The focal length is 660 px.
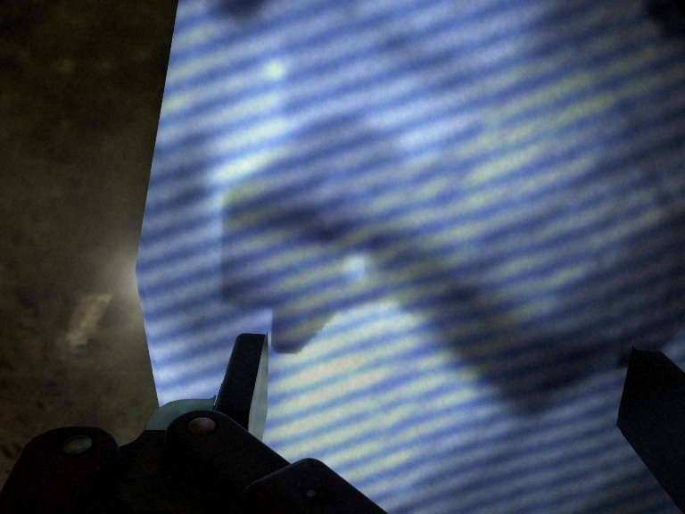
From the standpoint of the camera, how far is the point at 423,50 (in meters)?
0.157

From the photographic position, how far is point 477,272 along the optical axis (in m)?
0.169

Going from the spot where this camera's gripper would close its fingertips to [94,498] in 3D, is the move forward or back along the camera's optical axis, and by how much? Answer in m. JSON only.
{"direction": "back", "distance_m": 0.075}

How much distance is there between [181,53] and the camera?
0.158 metres

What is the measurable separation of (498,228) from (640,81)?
52 mm

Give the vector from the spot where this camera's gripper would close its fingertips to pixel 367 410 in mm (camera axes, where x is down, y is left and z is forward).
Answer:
(17, 18, 11)

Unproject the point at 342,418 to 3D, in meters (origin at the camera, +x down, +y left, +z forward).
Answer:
(0.044, 0.000, 0.181)

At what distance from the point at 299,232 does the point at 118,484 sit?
8.2cm

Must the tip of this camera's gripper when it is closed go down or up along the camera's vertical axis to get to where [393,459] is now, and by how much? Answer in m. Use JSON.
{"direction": "down", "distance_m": 0.032}

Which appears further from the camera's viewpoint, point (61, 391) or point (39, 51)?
point (61, 391)

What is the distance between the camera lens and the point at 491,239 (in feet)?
0.545

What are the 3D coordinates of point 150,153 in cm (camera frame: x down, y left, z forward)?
(-2.8, 5.2, 18.0)

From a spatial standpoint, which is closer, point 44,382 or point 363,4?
point 363,4

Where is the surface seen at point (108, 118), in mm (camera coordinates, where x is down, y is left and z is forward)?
(-37, 63, 177)

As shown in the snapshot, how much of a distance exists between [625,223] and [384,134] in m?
0.066

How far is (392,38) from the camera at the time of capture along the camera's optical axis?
156 millimetres

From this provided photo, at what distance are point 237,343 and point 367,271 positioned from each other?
4.3cm

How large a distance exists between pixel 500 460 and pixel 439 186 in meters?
0.082

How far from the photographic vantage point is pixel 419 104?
15.9 centimetres

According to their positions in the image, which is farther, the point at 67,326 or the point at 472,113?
the point at 67,326

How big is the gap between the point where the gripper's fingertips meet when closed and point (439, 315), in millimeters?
10

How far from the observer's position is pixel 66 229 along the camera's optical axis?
186mm

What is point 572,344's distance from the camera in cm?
17.4

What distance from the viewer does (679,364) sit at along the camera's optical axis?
0.596 feet

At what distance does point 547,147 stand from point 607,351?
0.188 ft
